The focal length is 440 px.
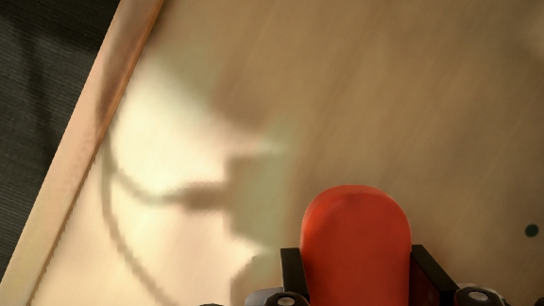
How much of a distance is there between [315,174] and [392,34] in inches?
3.27

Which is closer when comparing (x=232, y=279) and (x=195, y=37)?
(x=195, y=37)

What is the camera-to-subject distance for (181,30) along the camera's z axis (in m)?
0.22

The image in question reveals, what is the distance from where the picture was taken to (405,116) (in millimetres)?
237

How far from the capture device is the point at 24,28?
87.3cm

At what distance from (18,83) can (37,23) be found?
0.421ft

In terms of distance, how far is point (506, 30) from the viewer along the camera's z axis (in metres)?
0.23

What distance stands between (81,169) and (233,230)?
8.7 centimetres

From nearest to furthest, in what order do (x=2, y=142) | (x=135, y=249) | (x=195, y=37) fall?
(x=195, y=37), (x=135, y=249), (x=2, y=142)

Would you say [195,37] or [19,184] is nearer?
[195,37]

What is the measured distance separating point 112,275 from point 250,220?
0.08 m

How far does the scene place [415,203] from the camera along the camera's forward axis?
0.810 ft

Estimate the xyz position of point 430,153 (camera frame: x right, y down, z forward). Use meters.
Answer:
(0.086, 0.000, 0.241)

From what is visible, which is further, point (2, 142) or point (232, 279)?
point (2, 142)

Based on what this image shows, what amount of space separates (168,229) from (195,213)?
17 millimetres

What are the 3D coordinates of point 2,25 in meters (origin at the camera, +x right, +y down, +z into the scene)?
(-0.533, -0.251, 0.870)

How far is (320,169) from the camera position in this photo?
241 millimetres

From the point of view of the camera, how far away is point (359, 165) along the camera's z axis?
241mm

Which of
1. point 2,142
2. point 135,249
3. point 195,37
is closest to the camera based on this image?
point 195,37

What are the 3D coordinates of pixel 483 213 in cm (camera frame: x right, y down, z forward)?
(11.8, 3.4, 24.9)

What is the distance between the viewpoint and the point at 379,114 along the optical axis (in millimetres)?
236

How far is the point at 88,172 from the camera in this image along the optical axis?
23.8 centimetres

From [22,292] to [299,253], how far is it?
0.17 m
